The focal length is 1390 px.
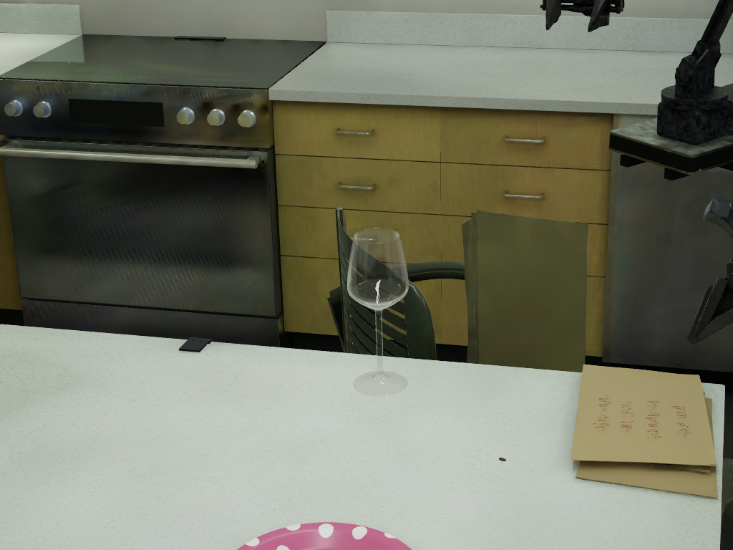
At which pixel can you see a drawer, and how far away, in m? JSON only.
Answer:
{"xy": [401, 185], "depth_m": 3.850}

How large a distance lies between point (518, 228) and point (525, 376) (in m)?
0.385

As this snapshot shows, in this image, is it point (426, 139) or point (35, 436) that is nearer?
point (35, 436)

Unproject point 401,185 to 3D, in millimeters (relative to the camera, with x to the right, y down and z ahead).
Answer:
(96, -247, 3852)

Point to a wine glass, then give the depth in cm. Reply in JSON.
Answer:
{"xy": [386, 261], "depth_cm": 185.5}

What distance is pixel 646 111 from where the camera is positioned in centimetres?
357.6

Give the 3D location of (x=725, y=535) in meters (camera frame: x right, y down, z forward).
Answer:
(0.773, 0.560, 2.987)

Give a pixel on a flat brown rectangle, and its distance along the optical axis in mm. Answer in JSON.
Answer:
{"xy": [623, 417], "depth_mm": 1811}

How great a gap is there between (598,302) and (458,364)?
1.889 metres

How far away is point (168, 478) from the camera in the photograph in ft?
5.680

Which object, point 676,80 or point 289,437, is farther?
point 676,80

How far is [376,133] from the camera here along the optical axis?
3.813 m

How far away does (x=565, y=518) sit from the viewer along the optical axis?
162.2 centimetres

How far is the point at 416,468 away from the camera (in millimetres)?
1738

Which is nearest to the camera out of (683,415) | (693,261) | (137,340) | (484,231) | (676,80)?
(683,415)

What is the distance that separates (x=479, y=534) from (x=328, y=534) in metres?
0.174

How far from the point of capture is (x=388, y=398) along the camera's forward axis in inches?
75.57

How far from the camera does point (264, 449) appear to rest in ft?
5.888

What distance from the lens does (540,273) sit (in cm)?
232.4

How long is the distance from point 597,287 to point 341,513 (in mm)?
2287
